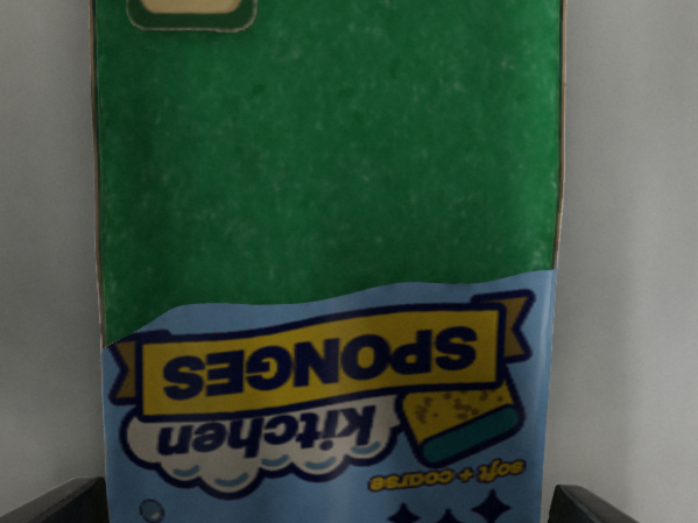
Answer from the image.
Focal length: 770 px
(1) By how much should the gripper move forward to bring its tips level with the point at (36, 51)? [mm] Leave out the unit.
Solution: 67
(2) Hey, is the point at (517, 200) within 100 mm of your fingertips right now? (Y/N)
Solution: Y.
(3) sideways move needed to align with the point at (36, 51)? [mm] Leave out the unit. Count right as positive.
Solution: -59
